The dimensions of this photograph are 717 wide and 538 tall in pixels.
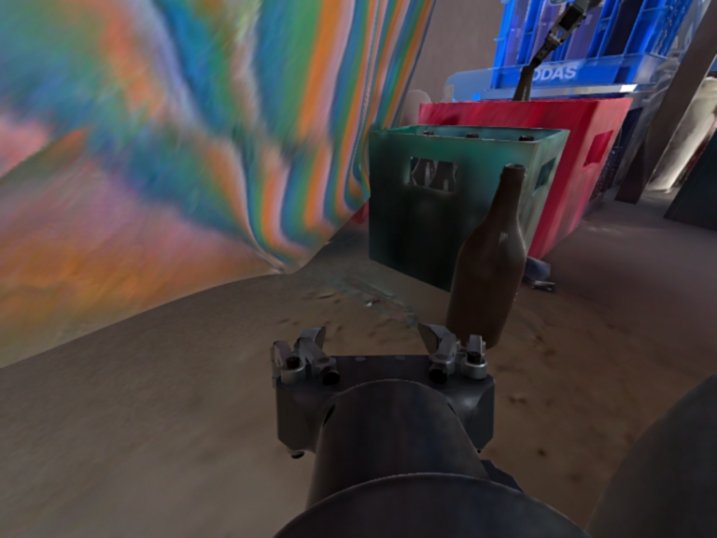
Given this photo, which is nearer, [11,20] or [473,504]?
[473,504]

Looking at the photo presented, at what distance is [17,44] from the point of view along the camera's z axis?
0.440 feet

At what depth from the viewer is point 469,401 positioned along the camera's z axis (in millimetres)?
102

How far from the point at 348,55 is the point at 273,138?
136mm

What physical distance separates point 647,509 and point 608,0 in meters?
1.06

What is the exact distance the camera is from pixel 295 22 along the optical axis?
24.0 centimetres

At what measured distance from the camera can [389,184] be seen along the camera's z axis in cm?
56.8

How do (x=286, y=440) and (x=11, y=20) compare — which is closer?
(x=286, y=440)

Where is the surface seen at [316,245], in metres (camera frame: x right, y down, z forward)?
(-0.067, -0.038, 0.437)

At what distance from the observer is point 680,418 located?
173 millimetres

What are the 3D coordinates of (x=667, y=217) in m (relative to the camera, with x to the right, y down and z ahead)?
(0.997, -0.167, 0.874)

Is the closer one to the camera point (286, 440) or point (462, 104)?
point (286, 440)

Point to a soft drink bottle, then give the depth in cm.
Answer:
(620, 32), 68.2 cm

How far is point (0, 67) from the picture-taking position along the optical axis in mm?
133

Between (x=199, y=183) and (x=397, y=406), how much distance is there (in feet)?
0.80

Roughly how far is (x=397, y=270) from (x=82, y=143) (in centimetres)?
56.0

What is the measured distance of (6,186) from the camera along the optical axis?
0.15 meters

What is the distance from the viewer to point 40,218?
160 mm
